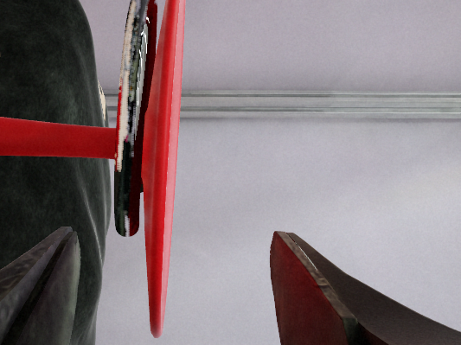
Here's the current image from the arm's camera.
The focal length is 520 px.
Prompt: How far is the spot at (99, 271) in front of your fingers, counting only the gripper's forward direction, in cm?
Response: 5.9 centimetres.

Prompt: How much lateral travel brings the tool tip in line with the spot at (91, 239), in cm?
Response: 4.6 centimetres to the left.

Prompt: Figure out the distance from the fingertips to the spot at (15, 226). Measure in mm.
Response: 106 millimetres.

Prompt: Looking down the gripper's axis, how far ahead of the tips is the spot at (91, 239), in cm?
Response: 6.5 centimetres.

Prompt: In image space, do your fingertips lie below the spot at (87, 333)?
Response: No.

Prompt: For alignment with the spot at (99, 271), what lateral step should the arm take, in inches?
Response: 1.7 inches to the left.

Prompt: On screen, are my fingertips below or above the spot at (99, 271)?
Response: Above.

